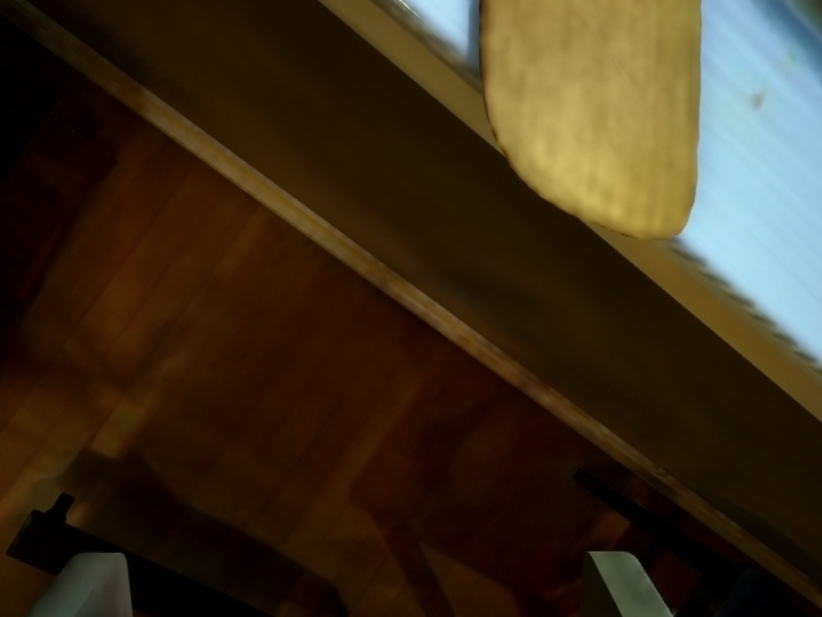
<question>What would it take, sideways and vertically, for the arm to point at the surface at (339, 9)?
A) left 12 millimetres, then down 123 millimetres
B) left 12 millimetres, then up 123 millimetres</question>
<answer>B</answer>
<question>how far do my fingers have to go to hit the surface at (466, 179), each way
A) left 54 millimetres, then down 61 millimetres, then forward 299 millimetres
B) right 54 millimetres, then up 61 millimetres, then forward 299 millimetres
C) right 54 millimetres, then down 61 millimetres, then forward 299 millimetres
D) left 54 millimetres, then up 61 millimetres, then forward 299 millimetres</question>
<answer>B</answer>
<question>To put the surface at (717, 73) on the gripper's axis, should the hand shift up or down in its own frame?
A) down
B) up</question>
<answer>B</answer>
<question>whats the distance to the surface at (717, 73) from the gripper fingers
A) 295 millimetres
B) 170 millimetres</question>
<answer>B</answer>
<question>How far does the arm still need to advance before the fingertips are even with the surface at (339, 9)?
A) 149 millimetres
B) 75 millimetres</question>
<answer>A</answer>
